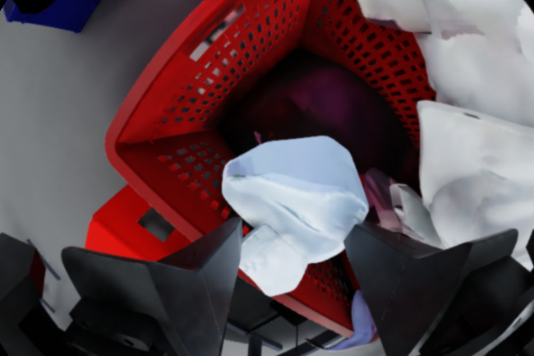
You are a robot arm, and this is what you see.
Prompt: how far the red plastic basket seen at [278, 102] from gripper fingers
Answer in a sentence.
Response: From the fingertips, the distance to the red plastic basket seen at [278, 102] comes to 430 millimetres.

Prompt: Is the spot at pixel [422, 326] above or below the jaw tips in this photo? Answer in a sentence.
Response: The spot at pixel [422, 326] appears below the jaw tips in the photo.

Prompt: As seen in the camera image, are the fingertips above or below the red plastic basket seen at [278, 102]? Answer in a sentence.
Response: In the camera image, the fingertips are below the red plastic basket seen at [278, 102].

